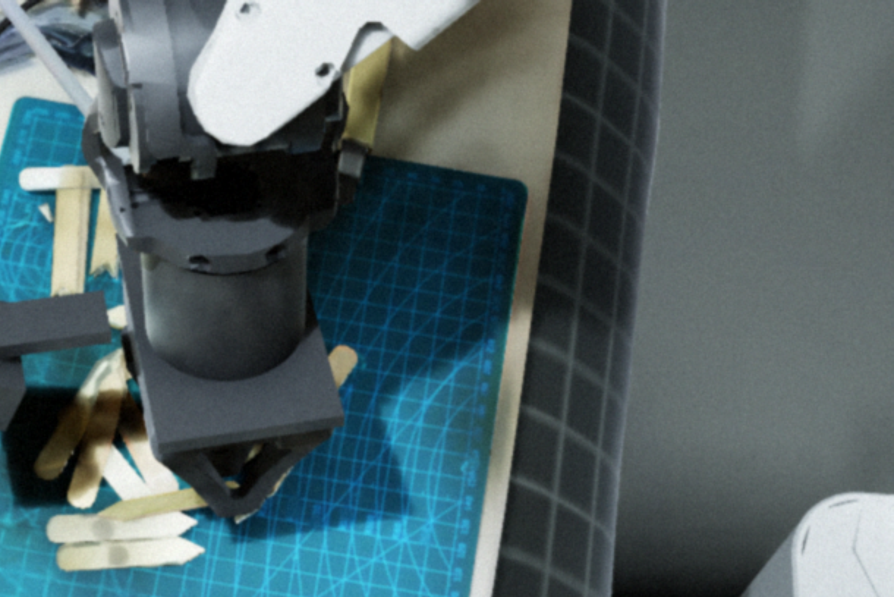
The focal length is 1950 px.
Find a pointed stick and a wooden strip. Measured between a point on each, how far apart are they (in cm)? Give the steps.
Pointed stick: pixel (117, 555), depth ≈ 76.4 cm
Wooden strip: pixel (63, 182), depth ≈ 82.8 cm
Gap across the image ≈ 15.5 cm
Depth gap = 82.8 - 76.4 = 6.4 cm
Straight-line distance = √(gap across the image² + depth gap²) = √(15.5² + 6.4²) = 16.8 cm
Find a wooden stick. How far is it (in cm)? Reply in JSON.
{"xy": [180, 496], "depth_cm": 77.2}
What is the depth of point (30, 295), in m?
0.812
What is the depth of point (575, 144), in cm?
88.5
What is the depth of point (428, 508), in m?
0.783
